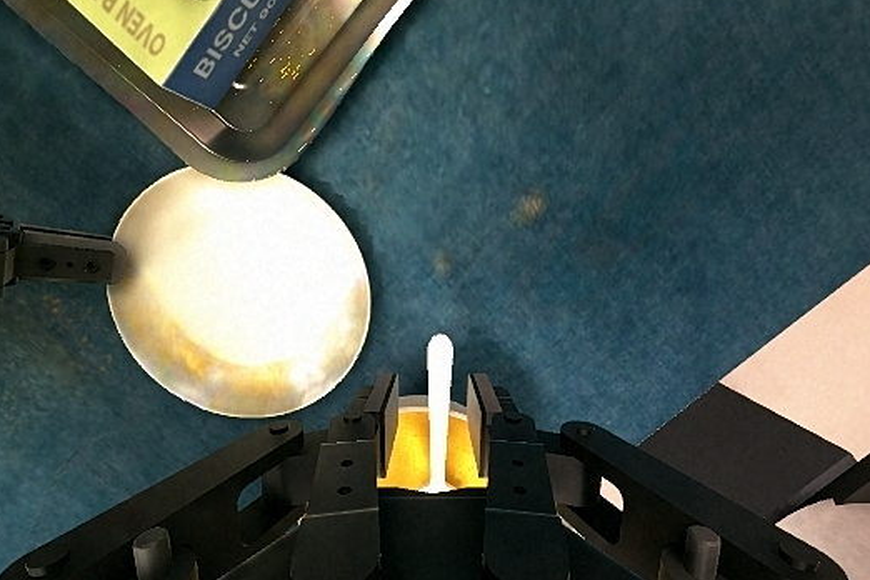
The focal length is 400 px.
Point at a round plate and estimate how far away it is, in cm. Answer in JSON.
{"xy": [287, 289], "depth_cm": 22.8}
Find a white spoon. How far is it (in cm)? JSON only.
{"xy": [440, 409], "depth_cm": 18.5}
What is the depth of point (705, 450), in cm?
35.0
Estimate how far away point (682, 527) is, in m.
0.077
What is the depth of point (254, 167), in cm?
19.9
